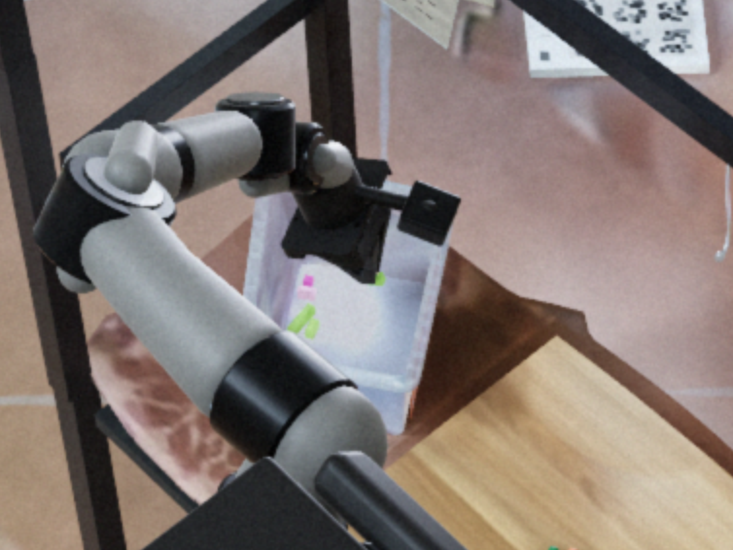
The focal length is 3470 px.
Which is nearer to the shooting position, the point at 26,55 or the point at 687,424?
the point at 26,55

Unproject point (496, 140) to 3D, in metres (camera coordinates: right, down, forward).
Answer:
(0.142, -0.147, 3.781)

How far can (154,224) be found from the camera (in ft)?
8.054

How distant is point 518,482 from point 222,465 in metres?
0.261

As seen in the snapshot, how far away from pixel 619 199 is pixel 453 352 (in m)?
0.678

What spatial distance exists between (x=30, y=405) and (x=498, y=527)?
31.16 inches

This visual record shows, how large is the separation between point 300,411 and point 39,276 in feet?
2.217

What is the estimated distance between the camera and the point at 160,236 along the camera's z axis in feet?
8.019

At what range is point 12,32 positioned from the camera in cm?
270.2

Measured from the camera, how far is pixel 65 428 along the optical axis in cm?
316.4

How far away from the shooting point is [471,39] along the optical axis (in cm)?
386.4

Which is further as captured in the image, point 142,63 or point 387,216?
point 142,63

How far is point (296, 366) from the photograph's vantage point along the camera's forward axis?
2.350 meters

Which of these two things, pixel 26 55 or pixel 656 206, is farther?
pixel 656 206

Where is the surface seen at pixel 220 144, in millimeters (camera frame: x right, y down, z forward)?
(-112, -100, 2655)

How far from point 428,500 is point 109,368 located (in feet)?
1.068

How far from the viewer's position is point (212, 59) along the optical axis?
2.944m

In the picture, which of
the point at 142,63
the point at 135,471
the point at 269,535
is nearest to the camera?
the point at 269,535

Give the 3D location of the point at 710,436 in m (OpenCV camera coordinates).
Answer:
(0.302, 0.142, 3.038)

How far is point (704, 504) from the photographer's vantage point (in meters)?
2.973

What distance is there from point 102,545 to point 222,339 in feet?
3.156

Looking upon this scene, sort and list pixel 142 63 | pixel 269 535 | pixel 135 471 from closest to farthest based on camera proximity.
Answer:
pixel 269 535
pixel 135 471
pixel 142 63

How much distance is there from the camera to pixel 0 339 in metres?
3.653
